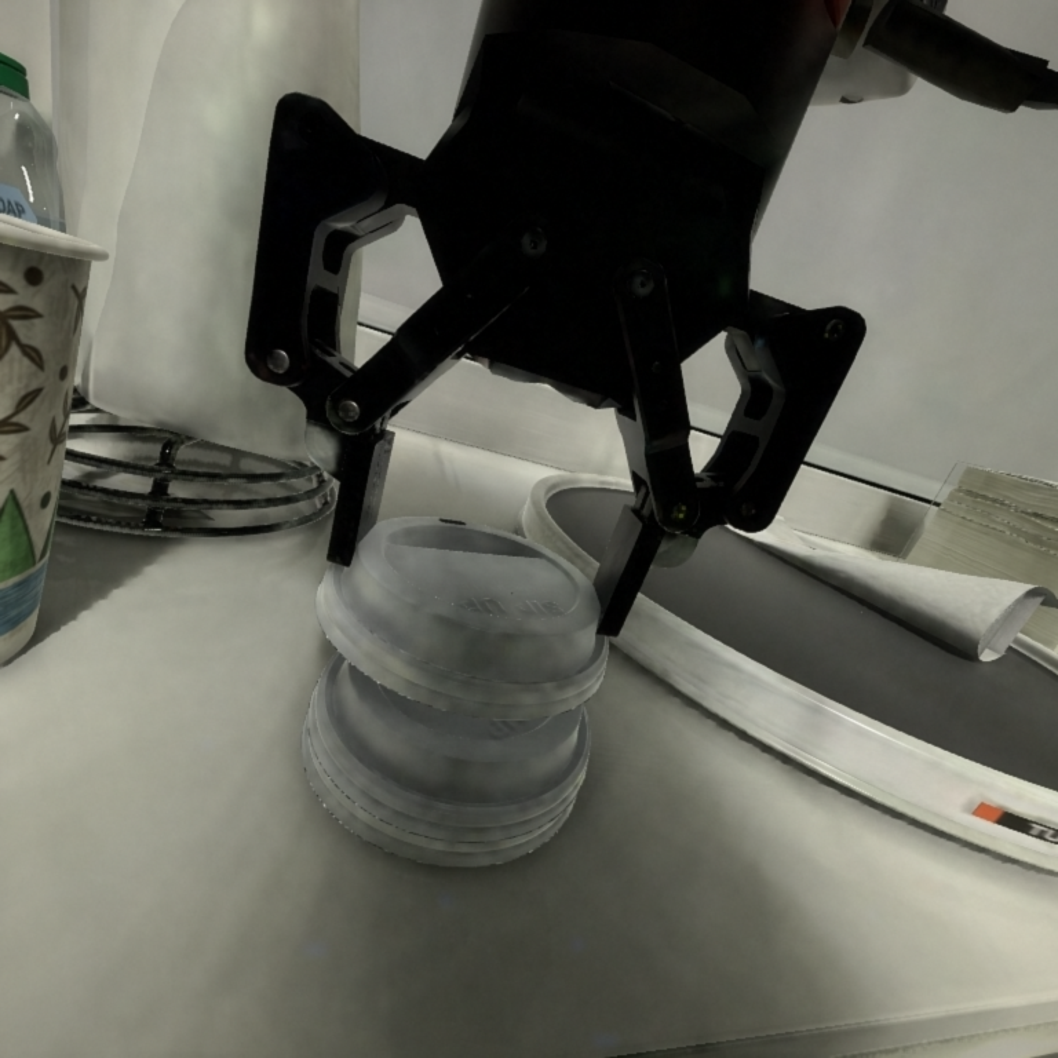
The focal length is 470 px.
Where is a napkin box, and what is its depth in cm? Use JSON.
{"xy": [956, 496], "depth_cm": 67.3}
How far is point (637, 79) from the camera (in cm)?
8.1
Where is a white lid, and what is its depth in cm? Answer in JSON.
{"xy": [441, 606], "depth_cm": 11.4}
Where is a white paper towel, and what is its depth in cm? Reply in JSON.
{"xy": [1000, 608], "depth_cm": 32.0}
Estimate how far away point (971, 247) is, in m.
0.75
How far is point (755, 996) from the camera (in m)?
0.11
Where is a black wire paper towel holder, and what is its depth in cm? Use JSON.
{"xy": [168, 471], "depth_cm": 21.0}
